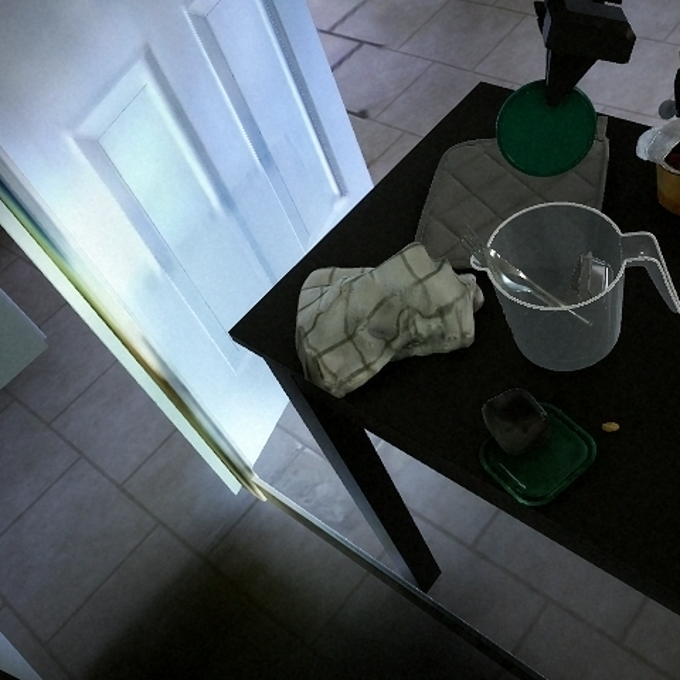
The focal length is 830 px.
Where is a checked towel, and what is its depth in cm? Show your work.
Position in the image: (390, 320)
Edge pixels: (296, 347), (474, 274)
Size in pixels = √((474 - 296)² + (347 - 274)²) = 192 px
Actual size ≈ 20.6 cm
Depth = focal length · actual size / size in pixels = 830 · 20.6 / 192 = 89.1 cm
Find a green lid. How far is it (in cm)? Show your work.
Position in the image: (522, 135)
Edge pixels: (497, 118), (594, 140)
Size in pixels = √((594 - 497)² + (140 - 118)²) = 99 px
Actual size ≈ 8.8 cm
Depth = focal length · actual size / size in pixels = 830 · 8.8 / 99 = 73.8 cm
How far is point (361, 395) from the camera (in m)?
0.85
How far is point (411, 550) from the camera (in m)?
1.38
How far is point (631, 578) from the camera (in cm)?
74.8
